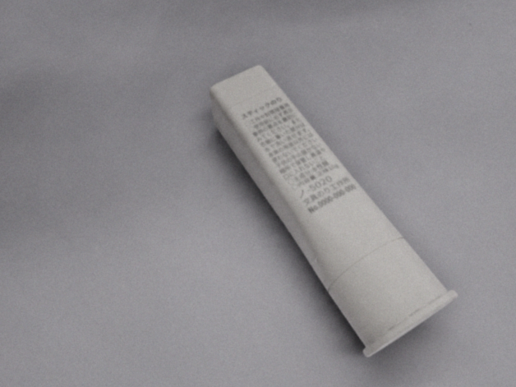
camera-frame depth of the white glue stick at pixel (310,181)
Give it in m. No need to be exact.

The photo places the white glue stick at pixel (310,181) at a depth of 0.11 metres.

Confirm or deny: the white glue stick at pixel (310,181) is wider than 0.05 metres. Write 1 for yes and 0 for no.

0

